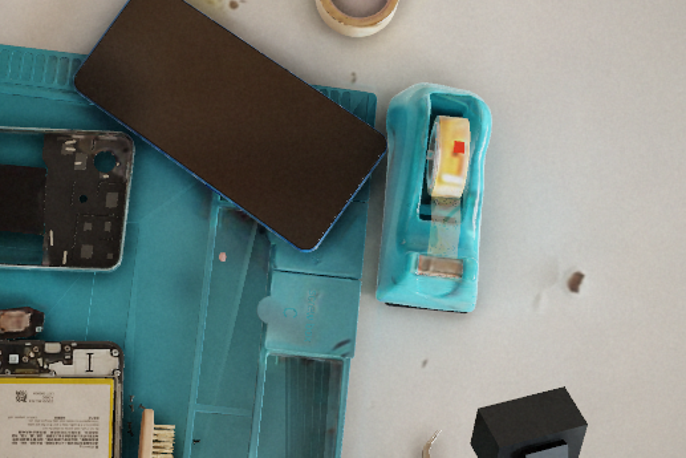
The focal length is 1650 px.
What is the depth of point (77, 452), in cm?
84.8
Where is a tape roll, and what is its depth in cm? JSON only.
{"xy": [442, 158], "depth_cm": 83.8}
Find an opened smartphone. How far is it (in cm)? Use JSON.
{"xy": [44, 363], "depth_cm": 85.9}
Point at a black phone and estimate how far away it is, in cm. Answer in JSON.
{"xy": [214, 89], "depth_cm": 89.3}
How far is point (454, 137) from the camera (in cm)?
84.1
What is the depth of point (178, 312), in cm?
87.8
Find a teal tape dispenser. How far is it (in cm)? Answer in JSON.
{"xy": [413, 262], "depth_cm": 84.0}
